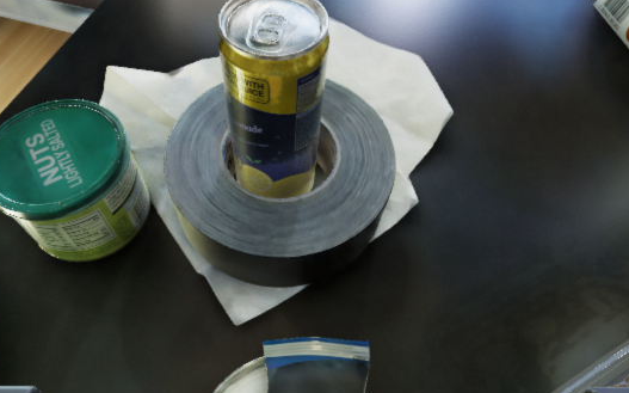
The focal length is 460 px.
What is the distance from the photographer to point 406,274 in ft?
1.03

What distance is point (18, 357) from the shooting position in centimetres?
26.6

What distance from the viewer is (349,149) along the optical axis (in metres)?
0.31

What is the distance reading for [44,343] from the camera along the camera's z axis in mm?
272

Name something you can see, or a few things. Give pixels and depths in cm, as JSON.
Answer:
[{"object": "thick dark ring", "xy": [204, 184], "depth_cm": 28.6}, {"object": "drink can", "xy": [267, 100], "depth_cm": 23.2}, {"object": "green lidded jar", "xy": [129, 203], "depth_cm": 29.2}]

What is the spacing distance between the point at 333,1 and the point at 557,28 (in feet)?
0.74

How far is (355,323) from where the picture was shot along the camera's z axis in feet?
0.96

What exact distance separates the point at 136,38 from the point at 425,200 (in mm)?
306

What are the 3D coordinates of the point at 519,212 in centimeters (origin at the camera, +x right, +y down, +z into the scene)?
(15.1, 1.1, 34.7)

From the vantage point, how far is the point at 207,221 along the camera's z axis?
0.27m

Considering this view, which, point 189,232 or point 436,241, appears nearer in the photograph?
point 189,232

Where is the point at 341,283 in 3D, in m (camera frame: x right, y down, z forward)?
(0.018, 0.058, 0.307)

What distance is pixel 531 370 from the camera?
28.5cm

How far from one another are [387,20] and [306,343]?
0.36m

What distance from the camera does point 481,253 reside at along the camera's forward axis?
32.6 centimetres

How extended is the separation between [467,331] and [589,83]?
27.5 centimetres

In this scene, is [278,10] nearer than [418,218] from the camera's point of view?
Yes
